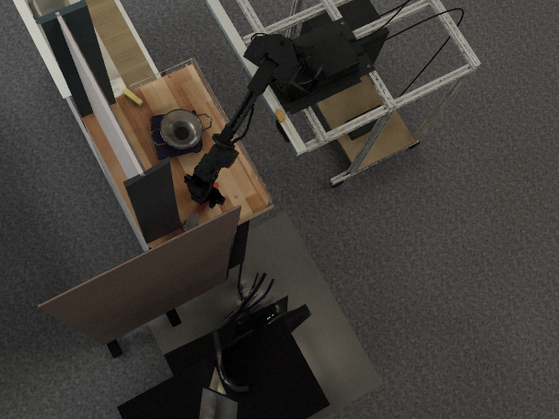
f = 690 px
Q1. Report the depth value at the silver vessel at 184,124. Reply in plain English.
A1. The camera is 1.61 m from the silver vessel at 184,124.

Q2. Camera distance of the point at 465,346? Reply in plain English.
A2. Looks like 2.16 m.

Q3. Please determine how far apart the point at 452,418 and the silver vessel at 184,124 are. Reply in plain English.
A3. roughly 1.21 m

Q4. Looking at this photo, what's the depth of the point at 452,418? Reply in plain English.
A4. Looks like 2.09 m.

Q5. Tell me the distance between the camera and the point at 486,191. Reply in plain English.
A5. About 2.31 m from the camera.

